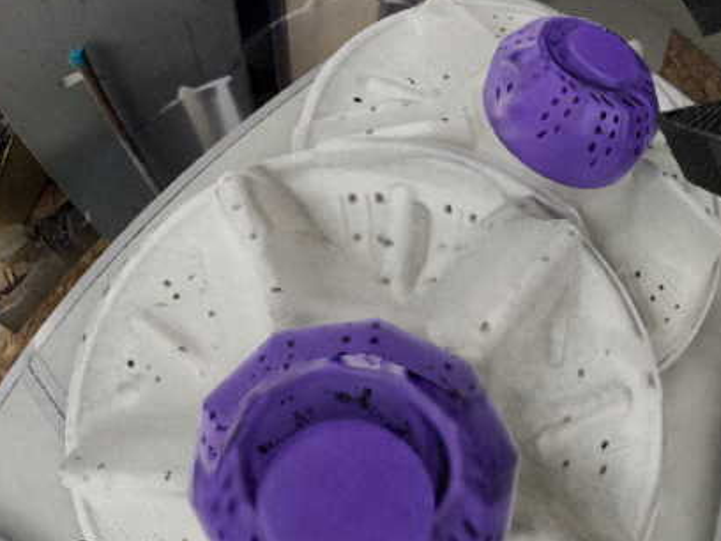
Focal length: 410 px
1. How far into the scene is the broom handle at 92,80, counting from the camera in centimeters? No need to be exact.
The depth is 51 cm.
2. How far into the scene is the point at 57,296, counting from the camera in centimeters? No need to be exact.
The depth is 93 cm.
3. How far into the scene is the point at 202,467, counting from the camera in centimeters? No need to be exact.
The depth is 9 cm.
4. How far into the scene is the point at 412,388, counting from the camera in centimeters? No need to be exact.
The depth is 9 cm.
5. How far into the scene is the point at 103,540, counting from the camera in centimeters? No need to be exact.
The depth is 15 cm.
